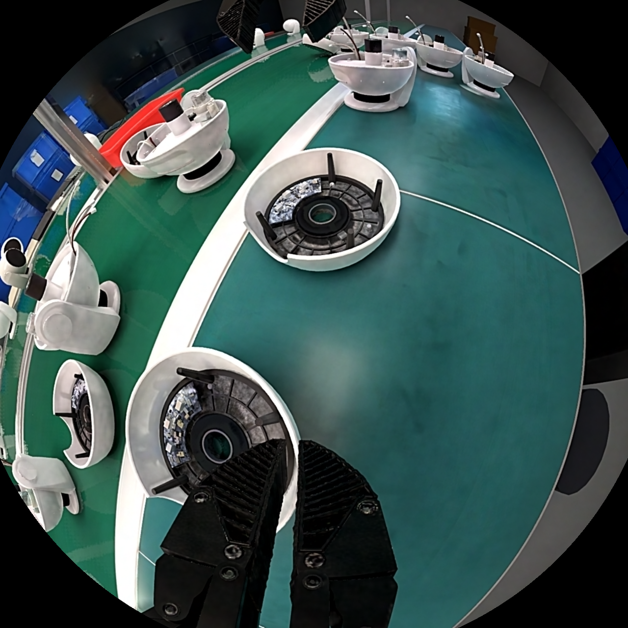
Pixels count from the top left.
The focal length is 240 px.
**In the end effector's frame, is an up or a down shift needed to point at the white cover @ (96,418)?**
down

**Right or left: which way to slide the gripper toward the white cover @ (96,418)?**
left

